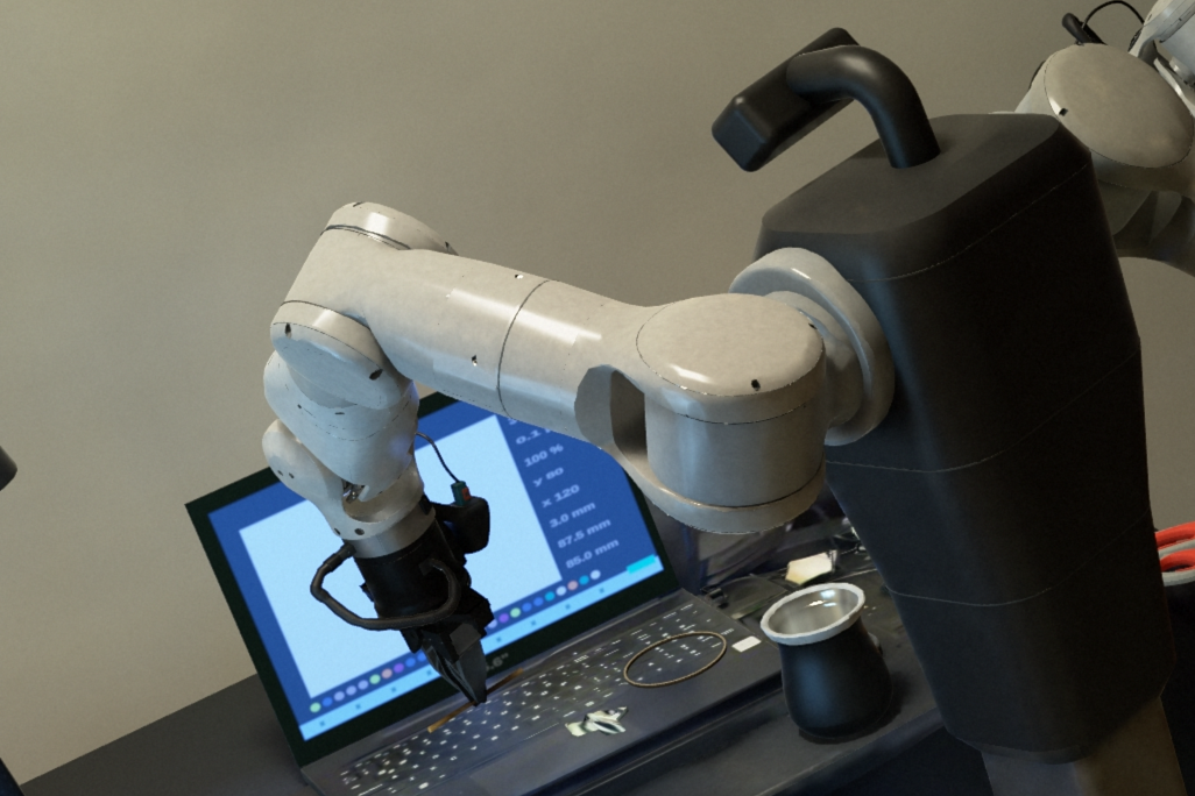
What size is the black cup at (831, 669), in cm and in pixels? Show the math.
True size ≈ 12.2 cm
Endpoints: (805, 588), (852, 734)
Size in the image = √((852 − 805)² + (734 − 588)²) = 153 px
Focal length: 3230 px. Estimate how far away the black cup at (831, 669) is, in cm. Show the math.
Depth = focal length × true size ÷ size in the image = 3230 × 12.2 ÷ 153 = 257.6 cm
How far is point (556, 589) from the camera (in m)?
2.731
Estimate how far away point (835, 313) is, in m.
2.025
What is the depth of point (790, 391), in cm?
195.4
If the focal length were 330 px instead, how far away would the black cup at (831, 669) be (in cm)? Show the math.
Depth = focal length × true size ÷ size in the image = 330 × 12.2 ÷ 153 = 26.3 cm
